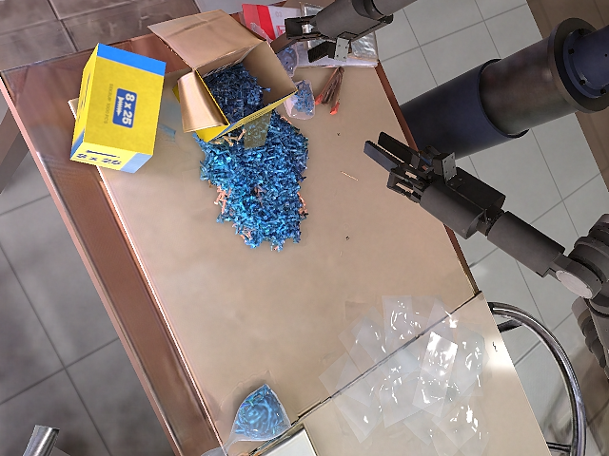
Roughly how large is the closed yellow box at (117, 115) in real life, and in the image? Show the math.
True size ≈ 16.8 cm
Edges: (109, 167), (127, 51)
Apparent size = √((127 - 109)² + (167 - 51)²) = 117 px
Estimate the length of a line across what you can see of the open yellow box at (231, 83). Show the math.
True size ≈ 23.7 cm
Edges: (207, 12), (253, 148)
Apparent size = √((253 - 207)² + (148 - 12)²) = 144 px
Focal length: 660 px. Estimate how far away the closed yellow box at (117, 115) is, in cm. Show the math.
Distance = focal length × true size / apparent size = 660 × 16.8 / 117 = 94.8 cm
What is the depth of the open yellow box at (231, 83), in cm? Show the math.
Distance = focal length × true size / apparent size = 660 × 23.7 / 144 = 108.6 cm
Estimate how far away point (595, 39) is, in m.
1.197
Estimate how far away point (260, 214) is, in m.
1.094
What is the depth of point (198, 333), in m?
1.009
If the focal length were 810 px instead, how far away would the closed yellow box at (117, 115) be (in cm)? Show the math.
Distance = focal length × true size / apparent size = 810 × 16.8 / 117 = 116.3 cm
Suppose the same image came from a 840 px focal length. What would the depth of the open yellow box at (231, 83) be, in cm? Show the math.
Distance = focal length × true size / apparent size = 840 × 23.7 / 144 = 138.2 cm
